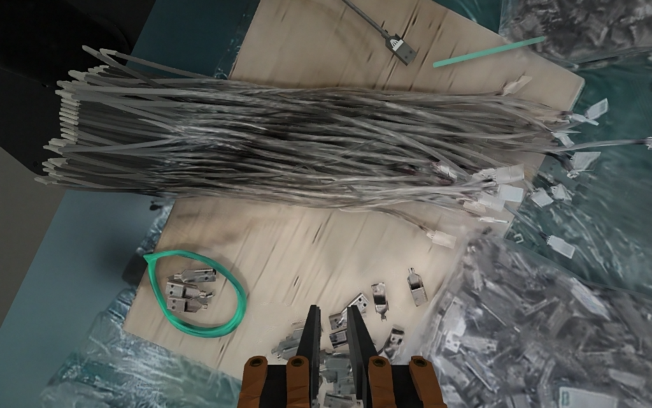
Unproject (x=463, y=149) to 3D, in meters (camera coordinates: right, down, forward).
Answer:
(0.113, -0.045, 0.218)

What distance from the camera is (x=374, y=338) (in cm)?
25.6

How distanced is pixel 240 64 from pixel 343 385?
1.022 feet

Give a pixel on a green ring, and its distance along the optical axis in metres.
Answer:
(240, 310), 0.247 metres

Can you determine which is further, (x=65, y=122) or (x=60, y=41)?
(x=60, y=41)

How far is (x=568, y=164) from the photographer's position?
0.730 feet

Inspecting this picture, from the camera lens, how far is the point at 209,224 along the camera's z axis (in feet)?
0.818

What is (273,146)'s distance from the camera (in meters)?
0.220

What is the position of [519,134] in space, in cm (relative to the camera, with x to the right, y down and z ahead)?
(15.9, -5.8, 22.0)

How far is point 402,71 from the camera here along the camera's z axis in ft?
0.790

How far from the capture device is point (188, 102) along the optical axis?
20.6cm

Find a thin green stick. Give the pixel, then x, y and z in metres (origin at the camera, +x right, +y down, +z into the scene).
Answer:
[439, 64], at (0.100, -0.123, 0.235)

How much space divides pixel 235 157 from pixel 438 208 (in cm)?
19.0

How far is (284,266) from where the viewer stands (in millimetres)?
252

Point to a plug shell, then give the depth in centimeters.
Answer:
(378, 289), 24.7 centimeters

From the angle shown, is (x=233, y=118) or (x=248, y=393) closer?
(x=248, y=393)

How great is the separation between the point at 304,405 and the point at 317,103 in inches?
7.92

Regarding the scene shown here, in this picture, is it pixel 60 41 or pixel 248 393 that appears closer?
pixel 248 393

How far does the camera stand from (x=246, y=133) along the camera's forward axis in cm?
22.2

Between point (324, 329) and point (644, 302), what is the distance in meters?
0.282
